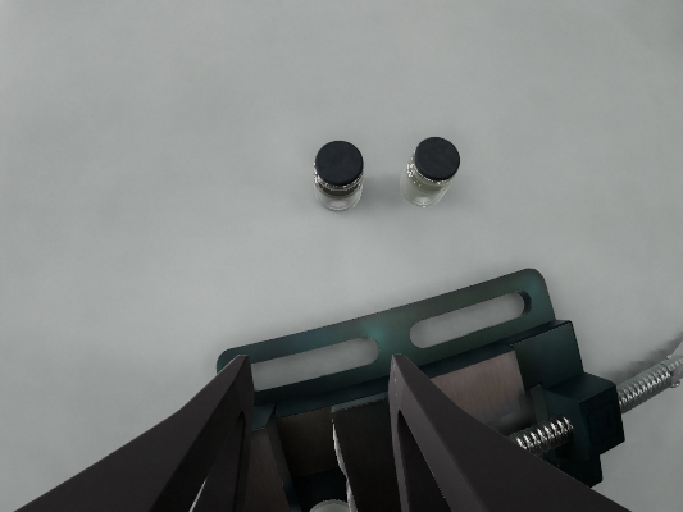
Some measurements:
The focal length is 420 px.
Tell me by how much the spot at x=32, y=9 is farther from the camera than the black stopper at x=437, y=154. (in cm) Leave out the unit.
5.7
Tell me by how much the spot at x=223, y=87 is farther from the camera than the glass vial at x=332, y=193. (in cm) Leave out the unit.
3.3
Tell me by how much the spot at x=196, y=362 is farther from the camera than the spot at x=238, y=357. (in cm) Leave out the unit.
7.5
How far does the camera sit from the spot at x=661, y=254 in cm? Leave out the unit.
19.1
Range to the spot at x=531, y=277 in cm? Leave out the unit.
17.9
distance camera the spot at x=431, y=254
(in cm) Leave out the unit.
18.8
Not the pixel distance, the real one: how far is the glass vial at x=332, y=193 from the black stopper at x=437, y=154 in cm? Leave out the unit.
4.6
